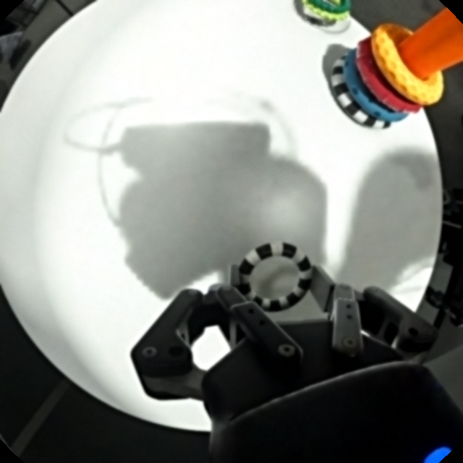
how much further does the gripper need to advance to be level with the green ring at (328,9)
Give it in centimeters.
4.3 centimetres

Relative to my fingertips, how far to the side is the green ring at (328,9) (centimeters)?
right: 8.1 centimetres

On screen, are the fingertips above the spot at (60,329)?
yes

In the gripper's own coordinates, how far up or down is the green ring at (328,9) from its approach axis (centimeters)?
up: 29.8 centimetres

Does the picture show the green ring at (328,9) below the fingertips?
no

